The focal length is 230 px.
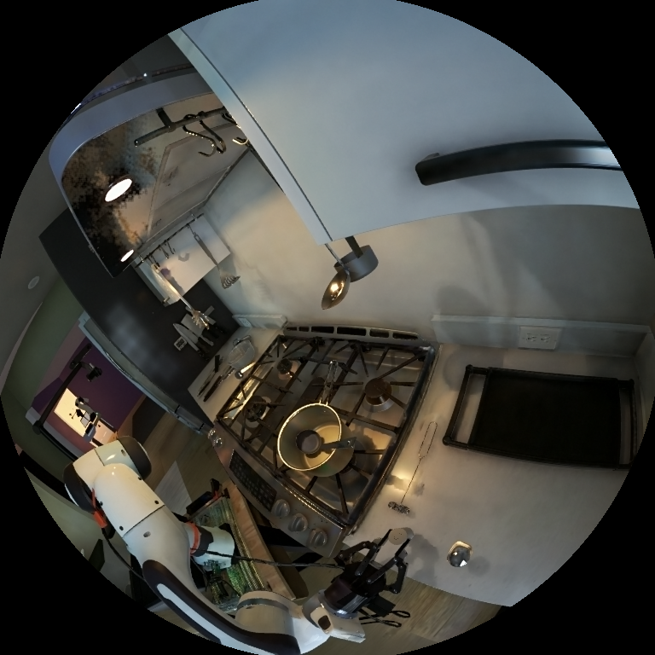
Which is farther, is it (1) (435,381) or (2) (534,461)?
(1) (435,381)

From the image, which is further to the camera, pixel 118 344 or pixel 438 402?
pixel 118 344

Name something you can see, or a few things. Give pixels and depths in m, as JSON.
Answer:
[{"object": "black tray", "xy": [550, 419], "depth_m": 0.301}, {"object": "metal pot", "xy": [321, 460], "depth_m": 0.521}]

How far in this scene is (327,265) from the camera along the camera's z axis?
726mm

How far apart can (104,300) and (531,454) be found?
1.97m

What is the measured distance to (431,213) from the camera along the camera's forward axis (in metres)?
0.14

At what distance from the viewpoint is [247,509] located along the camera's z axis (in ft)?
2.22

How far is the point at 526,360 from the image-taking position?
448 millimetres

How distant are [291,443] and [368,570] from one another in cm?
37.0

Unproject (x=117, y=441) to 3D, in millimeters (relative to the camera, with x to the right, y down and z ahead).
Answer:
(-420, 227, 282)

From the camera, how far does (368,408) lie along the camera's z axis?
659 millimetres

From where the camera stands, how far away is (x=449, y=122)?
82mm

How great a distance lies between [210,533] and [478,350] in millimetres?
1053

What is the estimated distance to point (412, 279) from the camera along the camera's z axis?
1.915 feet

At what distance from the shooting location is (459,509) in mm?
311

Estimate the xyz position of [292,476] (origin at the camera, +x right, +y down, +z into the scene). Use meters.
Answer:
(-0.102, 0.440, 0.579)

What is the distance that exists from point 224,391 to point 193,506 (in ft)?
2.08

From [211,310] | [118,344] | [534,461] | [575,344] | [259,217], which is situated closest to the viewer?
[534,461]
